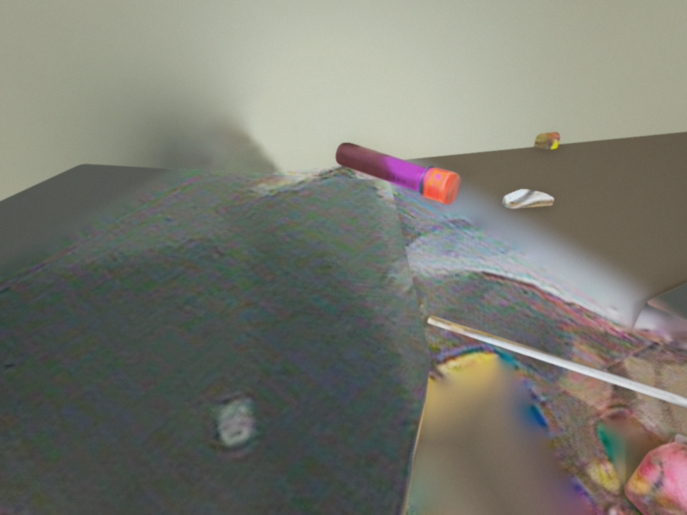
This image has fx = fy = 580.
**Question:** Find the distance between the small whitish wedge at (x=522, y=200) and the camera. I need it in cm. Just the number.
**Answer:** 37.2

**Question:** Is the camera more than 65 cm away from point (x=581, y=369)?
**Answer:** nope

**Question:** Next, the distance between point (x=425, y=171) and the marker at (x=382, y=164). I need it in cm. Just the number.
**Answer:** 3.0

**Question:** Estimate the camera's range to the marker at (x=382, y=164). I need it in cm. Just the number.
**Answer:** 38.6

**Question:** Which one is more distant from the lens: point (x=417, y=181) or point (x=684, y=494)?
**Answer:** point (x=417, y=181)

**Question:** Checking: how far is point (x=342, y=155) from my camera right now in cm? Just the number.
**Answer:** 39.9

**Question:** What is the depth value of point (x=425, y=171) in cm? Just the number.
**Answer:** 37.4

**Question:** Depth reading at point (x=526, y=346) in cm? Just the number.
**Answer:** 29.2

